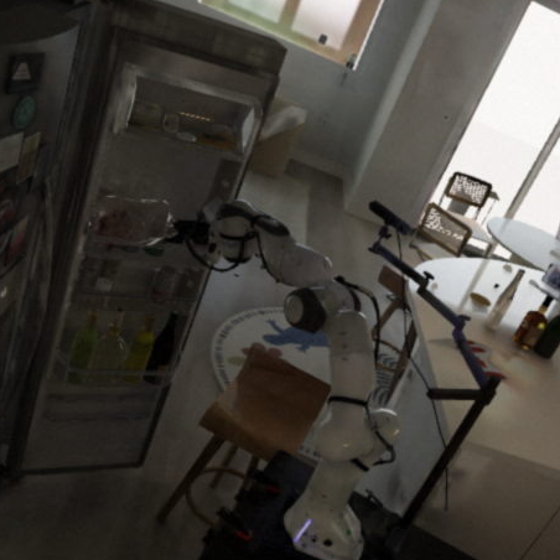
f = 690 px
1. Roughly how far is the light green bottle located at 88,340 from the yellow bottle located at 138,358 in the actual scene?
0.18 m
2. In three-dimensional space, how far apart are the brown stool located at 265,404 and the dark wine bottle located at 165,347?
0.49 m
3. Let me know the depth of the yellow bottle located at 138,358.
2.23 m
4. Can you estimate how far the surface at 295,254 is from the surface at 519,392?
1.33 m
